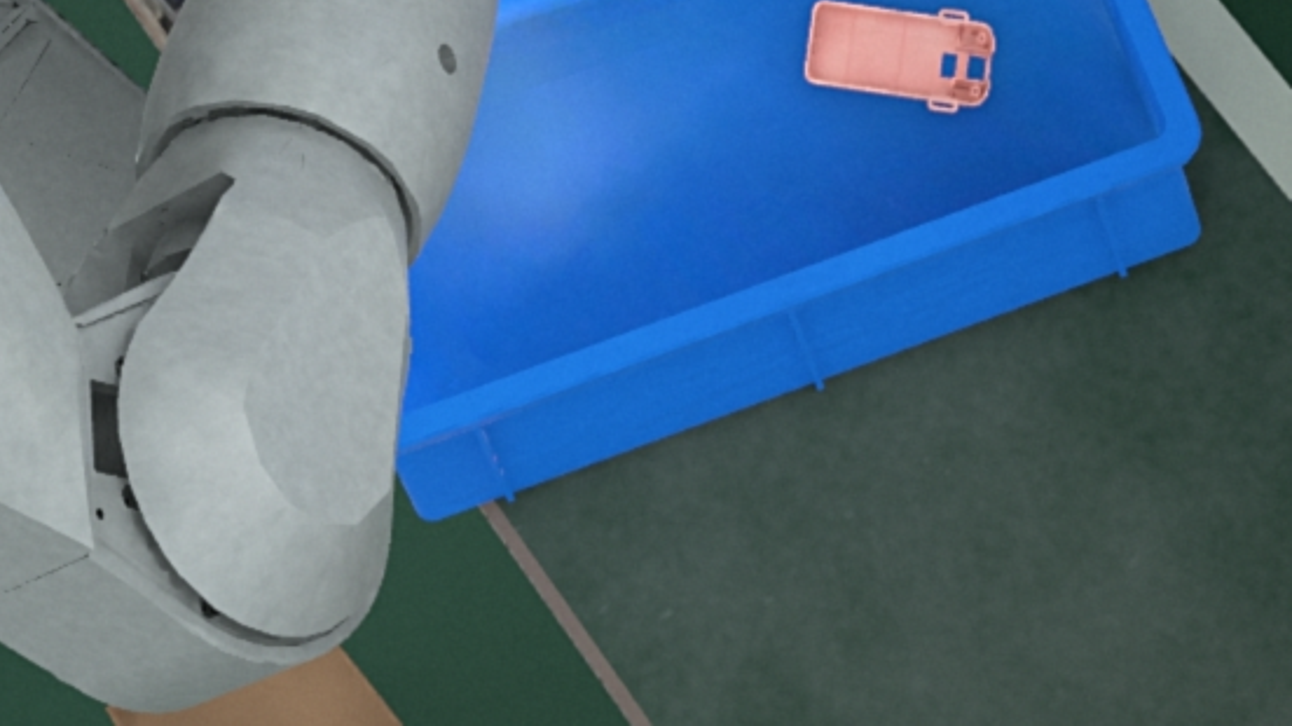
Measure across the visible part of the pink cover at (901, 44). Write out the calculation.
Real span ≈ 4.1 cm
Edges: (895, 95), (905, 11)
Span in the image = sqrt((905 - 895)^2 + (95 - 11)^2) = 85 px
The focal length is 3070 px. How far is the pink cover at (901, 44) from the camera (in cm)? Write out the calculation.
Depth = focal length * real span / span in the image = 3070 * 4.1 / 85 = 148.1 cm
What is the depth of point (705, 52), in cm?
150.3
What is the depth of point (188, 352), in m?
0.859
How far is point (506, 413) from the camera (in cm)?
137.0
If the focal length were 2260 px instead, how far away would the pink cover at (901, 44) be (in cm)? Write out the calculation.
Depth = focal length * real span / span in the image = 2260 * 4.1 / 85 = 109.0 cm
